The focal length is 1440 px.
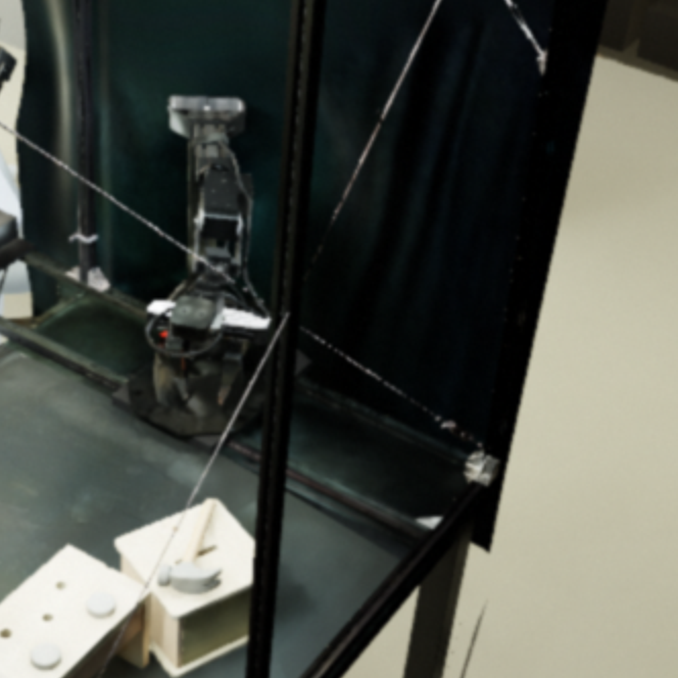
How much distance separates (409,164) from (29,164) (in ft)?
2.654

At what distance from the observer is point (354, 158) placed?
6.611 feet

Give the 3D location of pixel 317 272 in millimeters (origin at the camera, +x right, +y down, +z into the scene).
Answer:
(-32, -98, 2127)

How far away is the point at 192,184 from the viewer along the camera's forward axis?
204.0cm

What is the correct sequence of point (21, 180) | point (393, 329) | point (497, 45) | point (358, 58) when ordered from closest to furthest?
point (497, 45)
point (358, 58)
point (393, 329)
point (21, 180)

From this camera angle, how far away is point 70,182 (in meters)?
2.321

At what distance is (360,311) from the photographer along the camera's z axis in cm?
208.0

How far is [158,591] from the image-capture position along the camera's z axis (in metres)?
1.704

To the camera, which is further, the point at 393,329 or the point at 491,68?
the point at 393,329

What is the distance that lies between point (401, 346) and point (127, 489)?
17.13 inches

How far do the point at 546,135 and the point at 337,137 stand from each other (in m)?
0.418

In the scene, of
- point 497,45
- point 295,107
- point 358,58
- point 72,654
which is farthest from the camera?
point 358,58

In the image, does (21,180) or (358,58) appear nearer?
(358,58)

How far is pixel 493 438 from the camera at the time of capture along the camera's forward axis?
2.036 m

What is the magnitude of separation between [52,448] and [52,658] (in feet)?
1.723

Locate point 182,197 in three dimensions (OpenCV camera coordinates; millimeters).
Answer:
(-236, -214, 2178)

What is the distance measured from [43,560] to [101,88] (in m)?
0.724

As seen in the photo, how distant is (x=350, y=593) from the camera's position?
1.879 metres

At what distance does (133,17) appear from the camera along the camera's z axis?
2036 mm

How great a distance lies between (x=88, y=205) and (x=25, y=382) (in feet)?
0.998

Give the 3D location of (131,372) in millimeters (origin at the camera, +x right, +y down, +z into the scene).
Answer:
(-310, 51, 2152)

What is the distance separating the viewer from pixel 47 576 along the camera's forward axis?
5.521 ft

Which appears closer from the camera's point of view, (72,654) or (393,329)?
(72,654)
